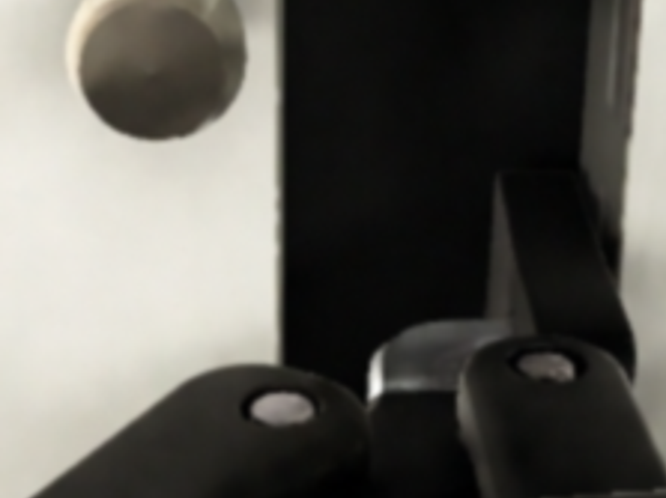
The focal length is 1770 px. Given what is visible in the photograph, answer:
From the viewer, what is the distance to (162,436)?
0.11 meters

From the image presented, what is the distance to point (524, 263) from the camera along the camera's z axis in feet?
0.47

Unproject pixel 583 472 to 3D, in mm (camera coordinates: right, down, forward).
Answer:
(15, 14, 109)

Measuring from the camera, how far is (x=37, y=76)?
0.458ft

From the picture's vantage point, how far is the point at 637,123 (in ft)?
0.47

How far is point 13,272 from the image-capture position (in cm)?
14.7

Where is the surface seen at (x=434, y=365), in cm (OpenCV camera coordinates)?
(0.8, 0.9, 13.5)

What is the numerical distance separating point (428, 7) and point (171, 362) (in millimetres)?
40

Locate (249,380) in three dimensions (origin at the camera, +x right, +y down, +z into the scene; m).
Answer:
(-0.006, 0.009, 0.120)

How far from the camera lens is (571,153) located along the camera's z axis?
167 millimetres

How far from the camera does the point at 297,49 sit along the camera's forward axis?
0.16 m

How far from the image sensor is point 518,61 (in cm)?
16.3

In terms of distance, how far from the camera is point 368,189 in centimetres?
16.9
